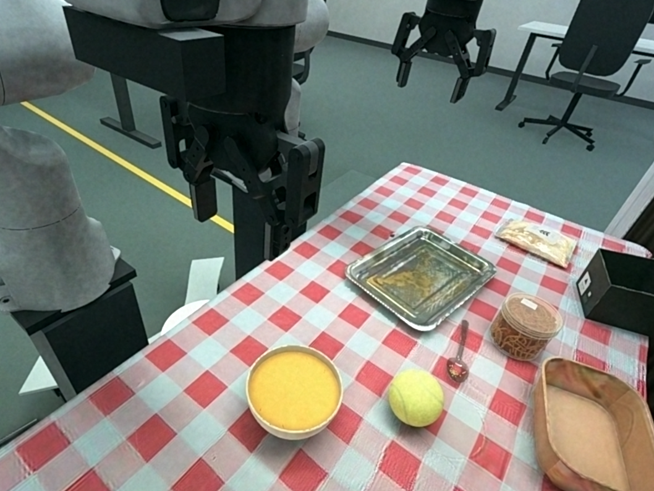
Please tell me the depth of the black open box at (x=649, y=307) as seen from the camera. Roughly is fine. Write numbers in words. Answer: sixty-three centimetres
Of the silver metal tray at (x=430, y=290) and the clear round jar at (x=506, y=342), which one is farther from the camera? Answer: the silver metal tray
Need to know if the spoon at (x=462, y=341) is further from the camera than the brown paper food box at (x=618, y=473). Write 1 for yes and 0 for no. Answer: 1
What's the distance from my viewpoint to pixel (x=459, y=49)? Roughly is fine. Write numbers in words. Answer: fifty-six centimetres
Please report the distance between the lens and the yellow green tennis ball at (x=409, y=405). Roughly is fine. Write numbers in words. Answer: forty-five centimetres
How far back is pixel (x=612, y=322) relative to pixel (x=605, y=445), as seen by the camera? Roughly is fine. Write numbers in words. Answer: eighteen centimetres
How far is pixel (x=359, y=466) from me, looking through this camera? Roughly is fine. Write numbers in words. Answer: forty-four centimetres
